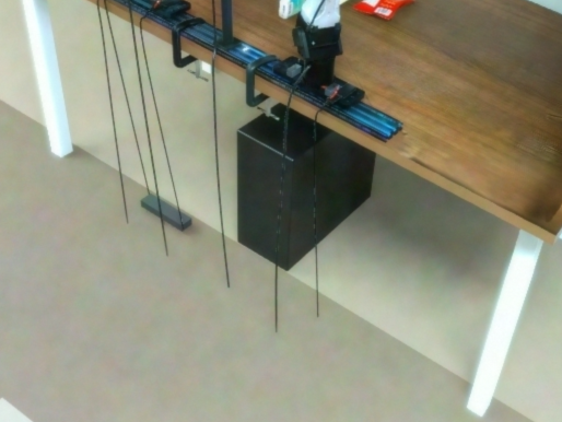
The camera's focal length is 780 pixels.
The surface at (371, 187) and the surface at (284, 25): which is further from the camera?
The surface at (371, 187).
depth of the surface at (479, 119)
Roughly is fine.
1.6m.
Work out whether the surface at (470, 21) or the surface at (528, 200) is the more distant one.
The surface at (470, 21).
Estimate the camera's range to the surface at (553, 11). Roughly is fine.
2.0m.
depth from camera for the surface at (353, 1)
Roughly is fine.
2.0m.
